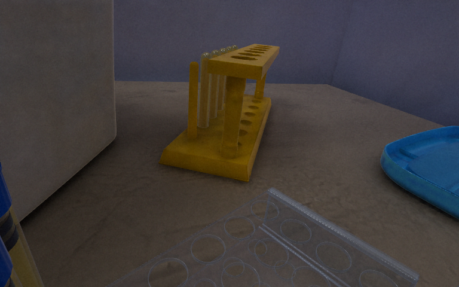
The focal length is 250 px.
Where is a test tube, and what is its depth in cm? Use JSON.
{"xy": [207, 78], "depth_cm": 24.3}
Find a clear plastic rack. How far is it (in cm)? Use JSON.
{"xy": [287, 225], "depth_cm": 14.1}
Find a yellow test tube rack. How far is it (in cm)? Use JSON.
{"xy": [245, 115], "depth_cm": 31.3}
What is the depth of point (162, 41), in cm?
50.0
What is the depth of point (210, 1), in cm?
49.8
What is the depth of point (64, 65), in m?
0.152
